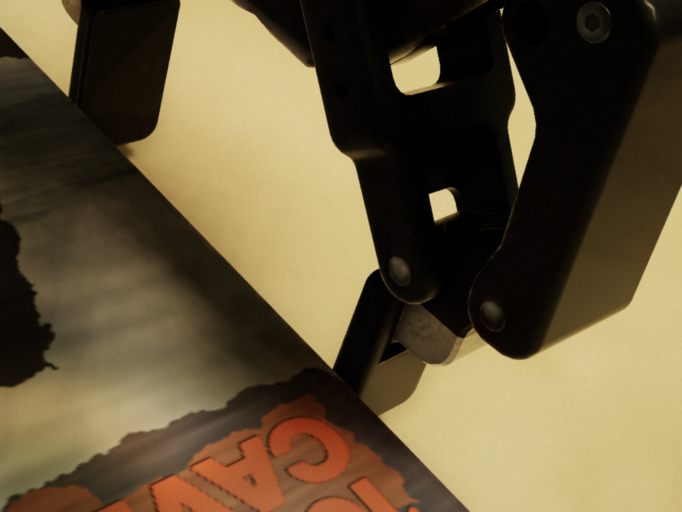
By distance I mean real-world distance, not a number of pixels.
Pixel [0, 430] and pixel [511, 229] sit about 0.080 meters from each other.
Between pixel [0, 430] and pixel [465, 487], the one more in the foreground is pixel [0, 430].
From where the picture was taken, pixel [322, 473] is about 0.174 meters away.
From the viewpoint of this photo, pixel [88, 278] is 0.192 meters away.
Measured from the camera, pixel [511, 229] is 0.160 meters away.
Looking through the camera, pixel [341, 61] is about 0.169 meters away.
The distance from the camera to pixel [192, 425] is 0.174 meters.
